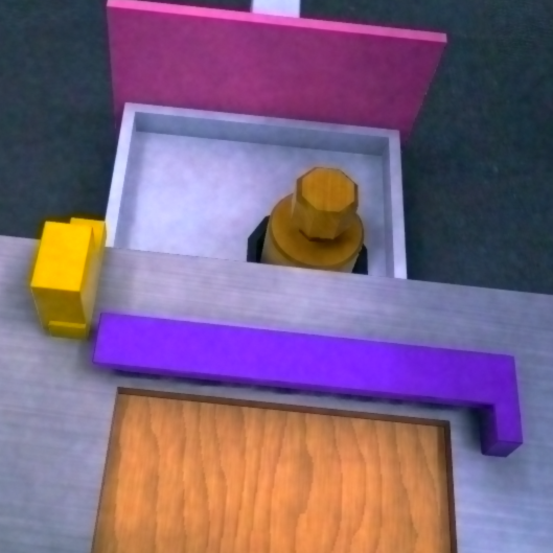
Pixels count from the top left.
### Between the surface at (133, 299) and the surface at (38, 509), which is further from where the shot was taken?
My answer is the surface at (133, 299).

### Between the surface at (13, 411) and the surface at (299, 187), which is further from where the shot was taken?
My answer is the surface at (299, 187).

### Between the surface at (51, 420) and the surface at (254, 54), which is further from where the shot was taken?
My answer is the surface at (254, 54).

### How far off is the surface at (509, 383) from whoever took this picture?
Maybe 16.8 cm.

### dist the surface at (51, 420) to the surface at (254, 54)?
14.2 cm or so.

